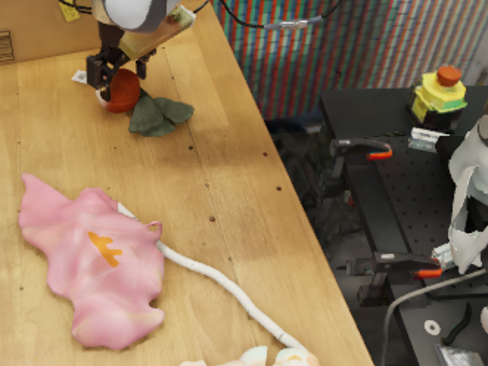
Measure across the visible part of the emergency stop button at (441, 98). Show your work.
Real span ≈ 9.5 cm
Opposite edges: (410, 90), (465, 104)
Span in the image = sqrt((465 - 410)^2 + (104 - 90)^2) = 57 px
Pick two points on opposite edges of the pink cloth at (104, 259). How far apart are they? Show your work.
Real span ≈ 16.5 cm
Opposite edges: (47, 261), (163, 258)
Span in the image = sqrt((163 - 47)^2 + (261 - 258)^2) = 116 px
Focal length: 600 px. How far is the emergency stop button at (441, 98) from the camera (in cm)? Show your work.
Distance from the camera = focal length * real span / span in the image = 600 * 9.5 / 57 = 100.0 cm
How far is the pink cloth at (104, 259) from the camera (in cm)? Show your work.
Distance from the camera = focal length * real span / span in the image = 600 * 16.5 / 116 = 85.3 cm
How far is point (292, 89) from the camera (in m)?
2.093
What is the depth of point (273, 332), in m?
0.802
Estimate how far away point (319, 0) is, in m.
1.875
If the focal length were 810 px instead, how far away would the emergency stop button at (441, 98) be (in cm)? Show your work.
Distance from the camera = focal length * real span / span in the image = 810 * 9.5 / 57 = 135.0 cm
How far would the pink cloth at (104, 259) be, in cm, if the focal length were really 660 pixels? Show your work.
Distance from the camera = focal length * real span / span in the image = 660 * 16.5 / 116 = 93.9 cm
